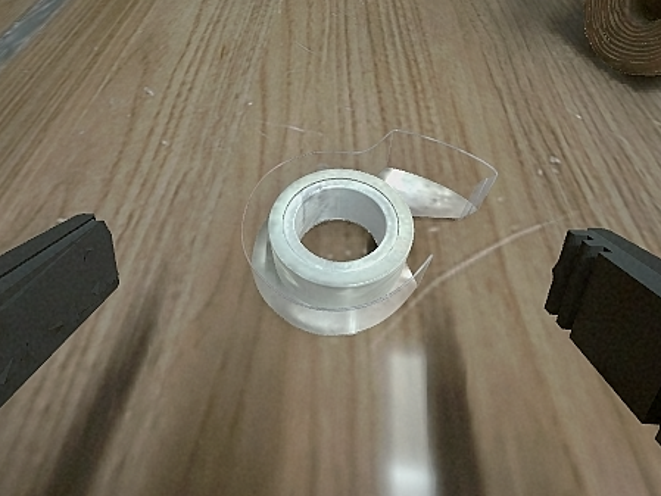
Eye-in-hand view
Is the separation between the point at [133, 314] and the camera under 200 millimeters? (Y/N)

Y

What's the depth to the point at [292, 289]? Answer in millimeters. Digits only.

116

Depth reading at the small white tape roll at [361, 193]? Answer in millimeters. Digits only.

121

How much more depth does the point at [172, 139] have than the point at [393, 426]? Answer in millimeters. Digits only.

56

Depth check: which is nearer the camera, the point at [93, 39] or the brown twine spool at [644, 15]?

brown twine spool at [644, 15]

